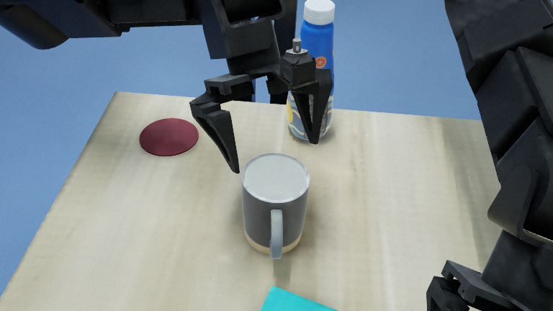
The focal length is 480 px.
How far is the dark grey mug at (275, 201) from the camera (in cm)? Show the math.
Real size ≈ 12.7 cm
Opposite edges: (275, 153), (275, 258)
Size in pixels = 258 - 153 = 105 px
Depth = focal length · real size / size in pixels = 480 · 12.7 / 105 = 58.1 cm
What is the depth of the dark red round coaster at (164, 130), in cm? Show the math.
Real size ≈ 9.1 cm
Opposite edges: (139, 137), (198, 137)
Size in pixels = 198 - 139 = 59 px
Depth = focal length · real size / size in pixels = 480 · 9.1 / 59 = 74.0 cm
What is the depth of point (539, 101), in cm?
42.8
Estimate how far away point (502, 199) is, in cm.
39.9
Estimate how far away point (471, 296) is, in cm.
36.4
